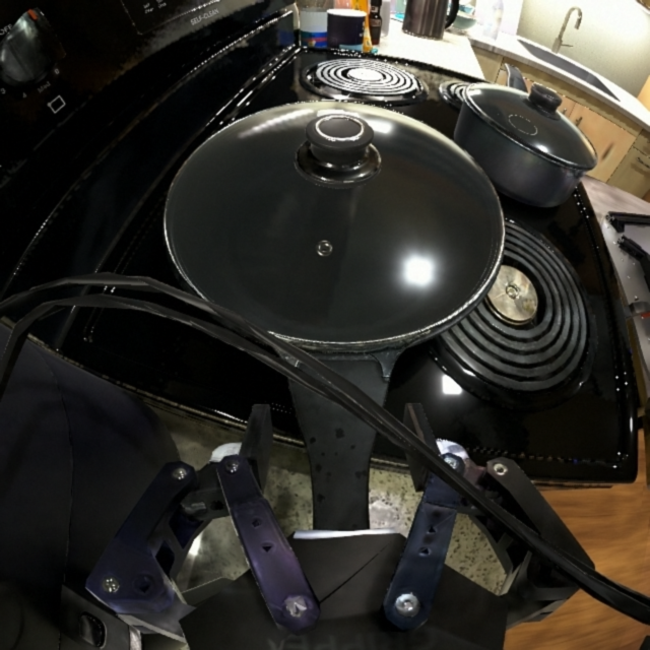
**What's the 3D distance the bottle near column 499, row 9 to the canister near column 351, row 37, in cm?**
97.1 cm

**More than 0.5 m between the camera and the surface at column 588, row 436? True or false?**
false

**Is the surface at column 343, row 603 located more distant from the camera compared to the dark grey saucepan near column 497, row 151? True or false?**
false

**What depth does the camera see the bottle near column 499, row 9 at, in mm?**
777 mm

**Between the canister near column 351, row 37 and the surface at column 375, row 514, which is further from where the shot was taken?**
the canister near column 351, row 37

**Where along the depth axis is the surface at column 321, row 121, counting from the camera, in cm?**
19.2 cm

